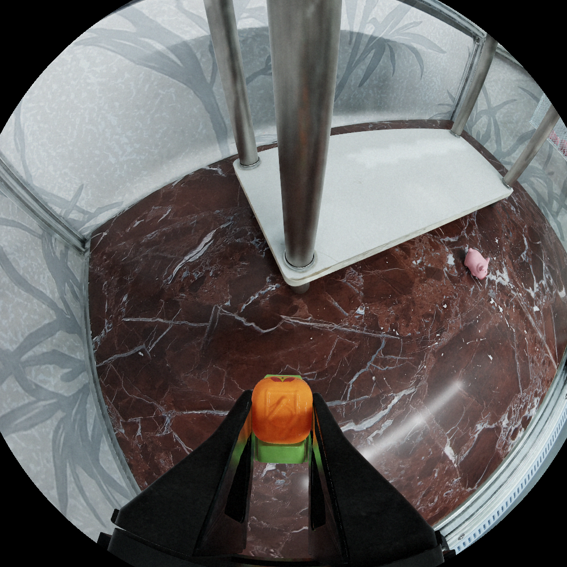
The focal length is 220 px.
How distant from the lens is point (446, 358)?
212 mm

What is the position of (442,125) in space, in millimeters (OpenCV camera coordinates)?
(490, -488, 434)

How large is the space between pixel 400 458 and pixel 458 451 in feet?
0.304

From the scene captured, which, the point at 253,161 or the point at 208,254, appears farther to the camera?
the point at 208,254

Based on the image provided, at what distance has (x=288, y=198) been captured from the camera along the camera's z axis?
0.376ft

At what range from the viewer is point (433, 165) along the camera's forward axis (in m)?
0.253

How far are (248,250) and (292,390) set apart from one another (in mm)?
227

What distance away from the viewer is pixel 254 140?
223 mm

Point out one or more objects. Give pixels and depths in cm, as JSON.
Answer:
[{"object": "green toy car", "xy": [278, 398], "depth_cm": 7.7}, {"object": "pink toy pig", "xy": [471, 258], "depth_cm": 23.7}]

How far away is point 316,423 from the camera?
2.65 inches

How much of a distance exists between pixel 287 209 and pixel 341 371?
177 millimetres

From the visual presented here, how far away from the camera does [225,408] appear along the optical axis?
0.210 metres

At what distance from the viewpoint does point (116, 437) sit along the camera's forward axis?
0.618 feet

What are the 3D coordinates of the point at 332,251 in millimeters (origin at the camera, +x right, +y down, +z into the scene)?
(45, -30, 200)

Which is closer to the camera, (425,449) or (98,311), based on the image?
(425,449)

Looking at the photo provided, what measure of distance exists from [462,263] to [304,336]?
26.3 centimetres

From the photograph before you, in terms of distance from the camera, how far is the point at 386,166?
248mm
